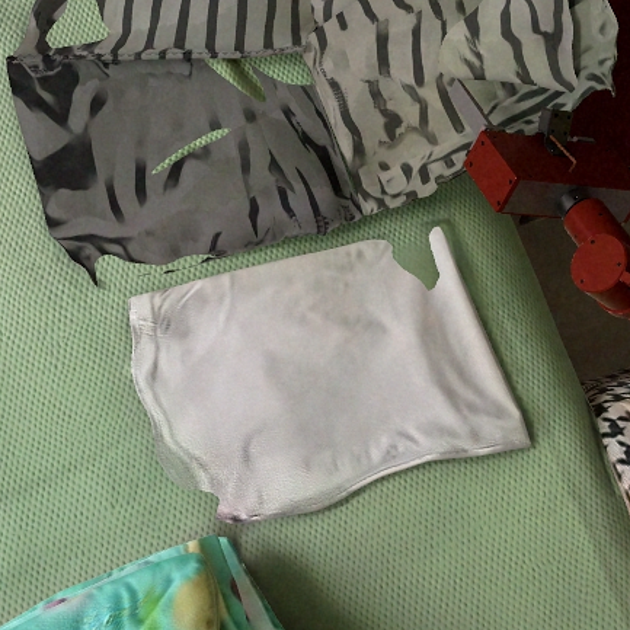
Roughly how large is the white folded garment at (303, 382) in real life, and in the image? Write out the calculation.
Real size ≈ 35.1 cm
Edges: (151, 422), (487, 335)
Apparent size = √((487 - 151)² + (422 - 335)²) = 347 px
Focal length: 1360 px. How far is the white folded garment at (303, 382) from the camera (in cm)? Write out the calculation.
Distance = focal length × real size / apparent size = 1360 × 35.1 / 347 = 137.6 cm
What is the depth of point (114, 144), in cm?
144.2
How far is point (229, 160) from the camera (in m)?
1.443
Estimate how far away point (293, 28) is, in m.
1.498
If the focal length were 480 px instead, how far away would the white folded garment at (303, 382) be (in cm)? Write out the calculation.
Distance = focal length × real size / apparent size = 480 × 35.1 / 347 = 48.6 cm
